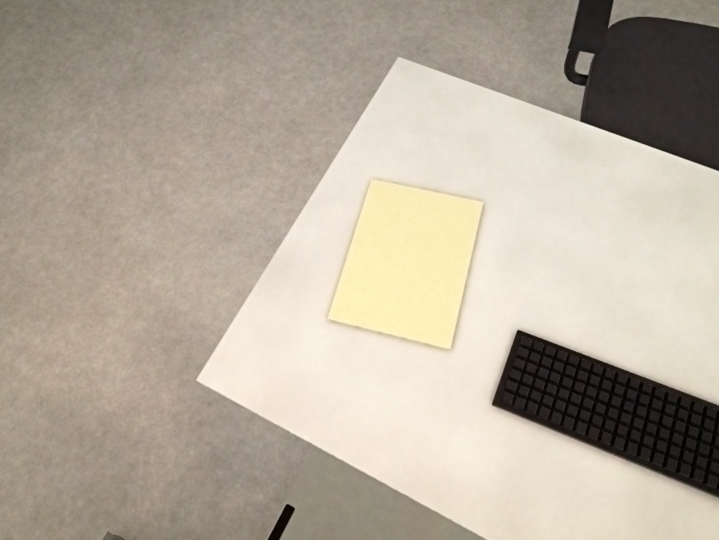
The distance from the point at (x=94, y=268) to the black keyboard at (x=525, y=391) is 58.6 inches.
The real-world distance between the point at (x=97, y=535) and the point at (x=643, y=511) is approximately 54.0 inches.
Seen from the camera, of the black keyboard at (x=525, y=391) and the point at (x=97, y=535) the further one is the point at (x=97, y=535).
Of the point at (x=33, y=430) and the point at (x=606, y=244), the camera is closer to the point at (x=606, y=244).
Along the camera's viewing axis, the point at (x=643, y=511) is 32.1 inches out.
